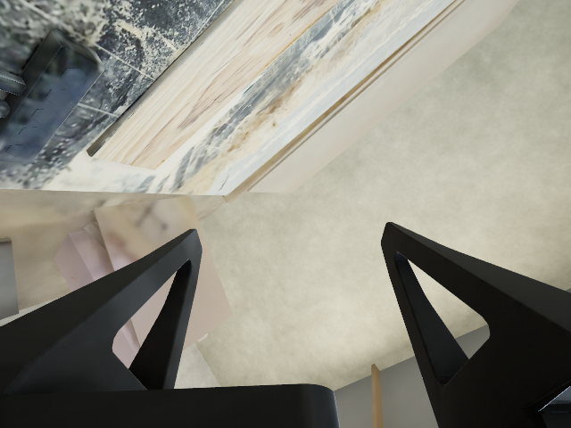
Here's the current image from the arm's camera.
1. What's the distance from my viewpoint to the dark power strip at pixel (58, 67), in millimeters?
340
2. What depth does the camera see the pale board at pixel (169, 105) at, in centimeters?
54.3
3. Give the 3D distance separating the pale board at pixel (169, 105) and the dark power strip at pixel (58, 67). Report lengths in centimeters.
21.3
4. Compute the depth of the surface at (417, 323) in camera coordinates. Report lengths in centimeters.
9.4
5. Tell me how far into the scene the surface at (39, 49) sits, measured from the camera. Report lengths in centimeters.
33.7
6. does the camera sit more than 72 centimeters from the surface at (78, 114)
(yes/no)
no
